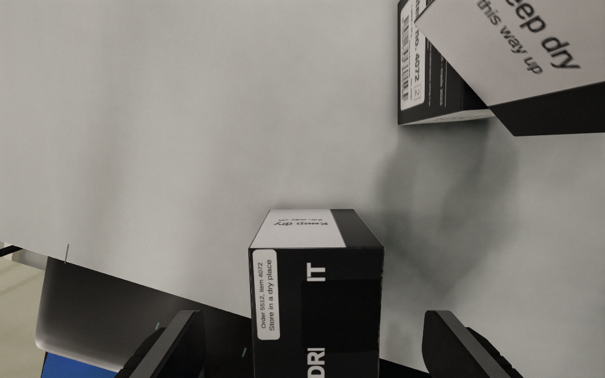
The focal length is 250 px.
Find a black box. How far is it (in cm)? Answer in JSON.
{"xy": [335, 256], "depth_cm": 8.4}
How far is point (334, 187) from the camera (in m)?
0.134
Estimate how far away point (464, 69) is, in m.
0.070
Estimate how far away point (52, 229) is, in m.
0.139
